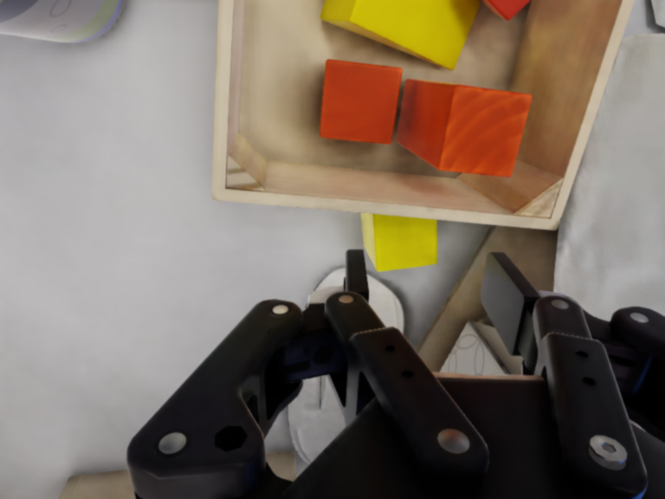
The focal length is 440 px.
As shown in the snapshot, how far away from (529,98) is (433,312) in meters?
0.137

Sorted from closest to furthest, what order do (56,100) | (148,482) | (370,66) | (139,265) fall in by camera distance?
(148,482) → (370,66) → (56,100) → (139,265)

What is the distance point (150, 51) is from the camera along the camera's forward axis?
18.4cm

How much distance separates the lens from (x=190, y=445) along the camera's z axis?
76 millimetres

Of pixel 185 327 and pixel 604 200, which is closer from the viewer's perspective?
pixel 604 200

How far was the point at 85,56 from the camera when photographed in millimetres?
182

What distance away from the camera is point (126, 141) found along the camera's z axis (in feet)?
0.646

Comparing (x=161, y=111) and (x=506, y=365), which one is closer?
(x=506, y=365)

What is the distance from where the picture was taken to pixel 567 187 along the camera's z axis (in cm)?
16.4

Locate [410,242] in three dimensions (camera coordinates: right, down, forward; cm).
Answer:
(3.6, -0.3, 19.9)

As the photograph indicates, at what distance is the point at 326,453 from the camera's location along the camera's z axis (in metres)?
0.080

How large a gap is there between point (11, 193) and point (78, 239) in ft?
0.110

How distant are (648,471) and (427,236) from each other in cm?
13.2

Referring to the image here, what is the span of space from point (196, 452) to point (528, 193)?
149 mm

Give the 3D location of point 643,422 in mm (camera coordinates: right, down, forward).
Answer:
(82, 45, 114)

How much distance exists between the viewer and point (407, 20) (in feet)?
0.575

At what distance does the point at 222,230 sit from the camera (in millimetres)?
219
